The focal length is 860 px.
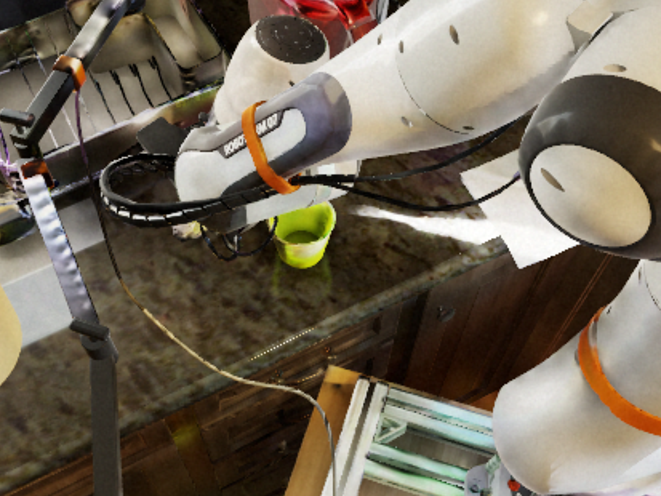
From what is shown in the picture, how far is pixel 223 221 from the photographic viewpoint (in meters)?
0.763

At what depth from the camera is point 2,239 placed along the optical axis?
1074 millimetres

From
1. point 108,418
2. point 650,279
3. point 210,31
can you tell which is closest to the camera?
point 650,279

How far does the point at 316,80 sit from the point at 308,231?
504 mm

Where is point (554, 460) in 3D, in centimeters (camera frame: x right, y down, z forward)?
(17.2, 16.4, 67.6)

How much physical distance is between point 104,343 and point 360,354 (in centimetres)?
60.8

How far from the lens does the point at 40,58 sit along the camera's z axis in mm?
1197

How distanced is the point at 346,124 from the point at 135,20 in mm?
622

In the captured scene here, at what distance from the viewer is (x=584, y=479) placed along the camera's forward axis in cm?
68.6

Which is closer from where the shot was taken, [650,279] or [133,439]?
[650,279]

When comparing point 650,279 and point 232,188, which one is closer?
point 650,279

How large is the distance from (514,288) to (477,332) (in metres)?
0.127

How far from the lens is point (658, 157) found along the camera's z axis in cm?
42.8

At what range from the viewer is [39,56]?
3.915 feet

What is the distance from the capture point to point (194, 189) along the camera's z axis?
758 mm

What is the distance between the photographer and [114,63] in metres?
1.179

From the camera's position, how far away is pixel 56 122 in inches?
45.05

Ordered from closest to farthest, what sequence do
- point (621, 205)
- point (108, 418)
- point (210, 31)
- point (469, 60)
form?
point (621, 205) → point (469, 60) → point (108, 418) → point (210, 31)

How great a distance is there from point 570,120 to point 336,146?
8.51 inches

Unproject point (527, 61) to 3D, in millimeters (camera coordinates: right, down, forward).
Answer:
(115, -110, 511)

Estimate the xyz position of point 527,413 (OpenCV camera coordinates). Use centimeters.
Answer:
(15.5, 13.1, 68.9)

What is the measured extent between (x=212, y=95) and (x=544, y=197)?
0.706 m
